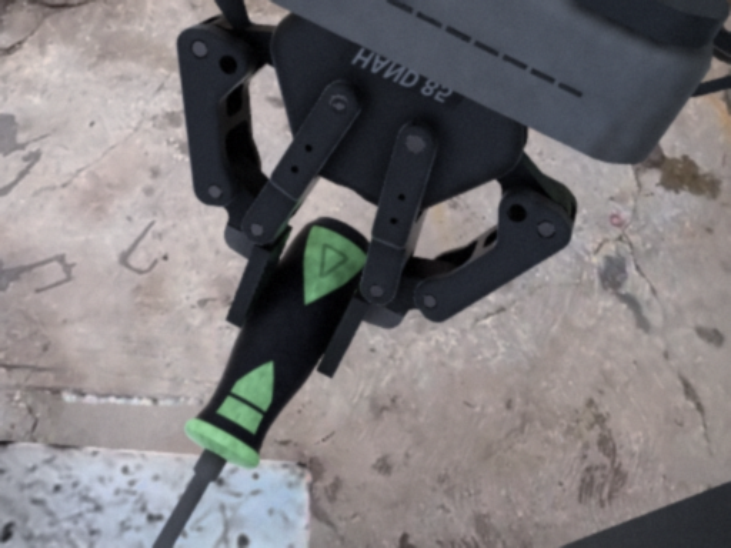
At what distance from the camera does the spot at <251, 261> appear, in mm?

approximately 298 mm

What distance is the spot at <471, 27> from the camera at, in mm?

approximately 158 mm

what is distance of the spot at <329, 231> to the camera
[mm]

approximately 318 mm

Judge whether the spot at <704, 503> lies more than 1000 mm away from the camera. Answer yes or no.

no

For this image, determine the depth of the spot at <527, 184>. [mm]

approximately 263 mm

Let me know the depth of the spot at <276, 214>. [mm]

approximately 282 mm

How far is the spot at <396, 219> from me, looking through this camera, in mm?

approximately 270 mm

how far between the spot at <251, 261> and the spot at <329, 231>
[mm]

approximately 35 mm

